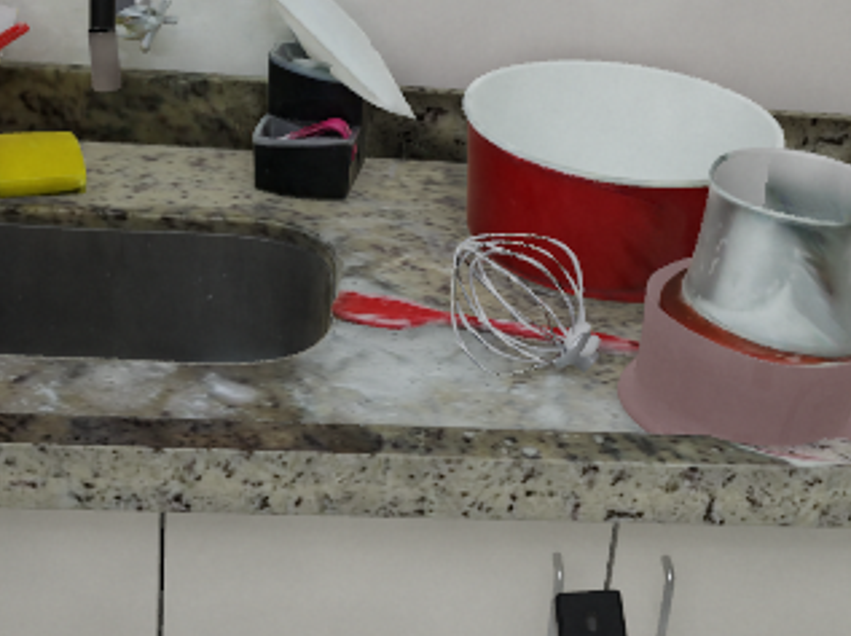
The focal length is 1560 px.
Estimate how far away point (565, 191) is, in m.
1.385
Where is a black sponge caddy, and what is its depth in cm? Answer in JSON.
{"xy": [302, 159], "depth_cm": 154.2}
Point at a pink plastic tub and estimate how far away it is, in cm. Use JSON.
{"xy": [669, 385], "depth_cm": 122.1}
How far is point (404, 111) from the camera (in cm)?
157.1
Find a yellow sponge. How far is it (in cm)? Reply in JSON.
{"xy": [41, 167], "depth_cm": 150.3}
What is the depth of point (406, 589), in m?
1.250
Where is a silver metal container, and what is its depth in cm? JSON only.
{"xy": [779, 221], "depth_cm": 119.6}
